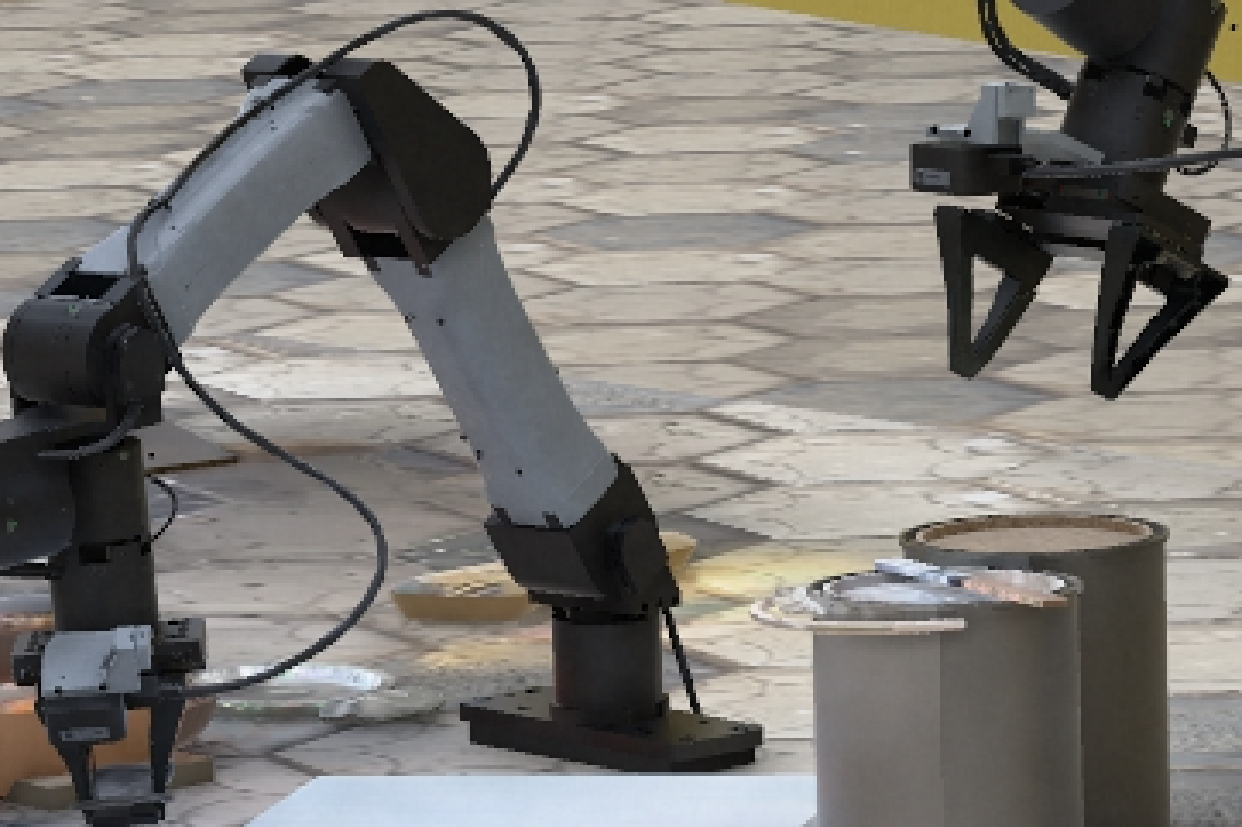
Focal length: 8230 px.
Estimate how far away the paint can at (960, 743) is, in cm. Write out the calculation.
True span ≈ 13.6 cm
Endpoints: (813, 747), (1080, 740)
Apparent span = √((1080 - 813)² + (747 - 740)²) = 267 px
Depth = focal length × true span / apparent span = 8230 × 13.6 / 267 = 419.2 cm
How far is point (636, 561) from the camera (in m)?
4.636
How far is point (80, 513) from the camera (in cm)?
437.1
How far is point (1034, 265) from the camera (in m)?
4.028
